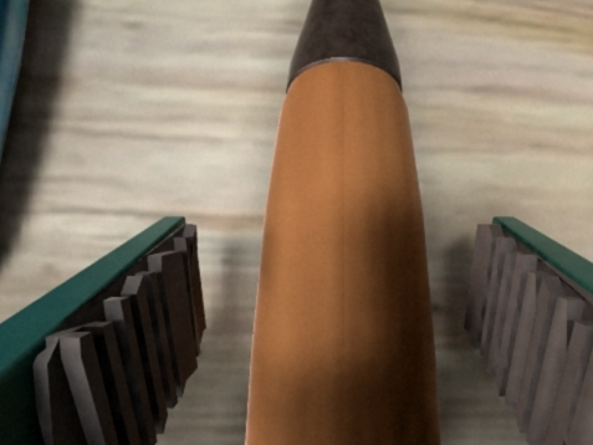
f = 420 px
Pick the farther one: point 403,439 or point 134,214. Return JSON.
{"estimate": "point 134,214"}
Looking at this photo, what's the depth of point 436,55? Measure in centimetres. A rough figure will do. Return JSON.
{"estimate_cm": 12}
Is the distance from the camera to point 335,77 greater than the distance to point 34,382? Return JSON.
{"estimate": true}
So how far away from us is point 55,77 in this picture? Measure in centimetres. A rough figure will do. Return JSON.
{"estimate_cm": 12}
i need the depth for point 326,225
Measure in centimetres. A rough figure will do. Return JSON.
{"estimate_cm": 8}
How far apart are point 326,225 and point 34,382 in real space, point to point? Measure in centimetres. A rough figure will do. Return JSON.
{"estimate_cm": 5}
